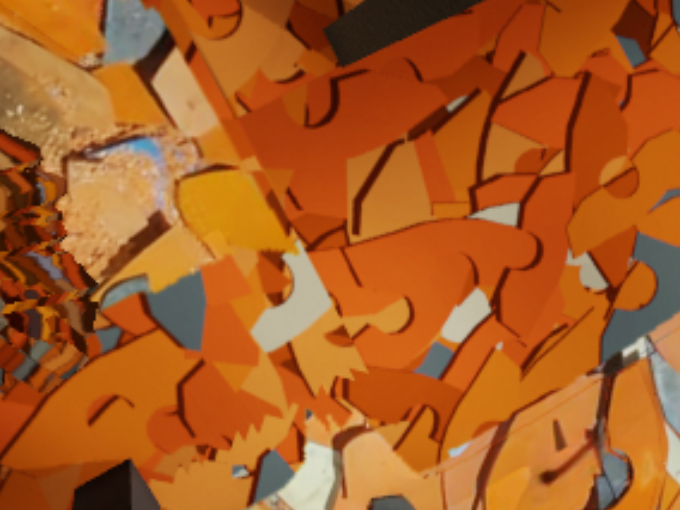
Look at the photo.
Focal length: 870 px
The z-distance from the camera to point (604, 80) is 0.654 meters.
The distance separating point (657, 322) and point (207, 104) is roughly 0.395 meters.
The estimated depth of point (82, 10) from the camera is 0.595 meters.
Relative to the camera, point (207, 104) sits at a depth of 0.615 meters.
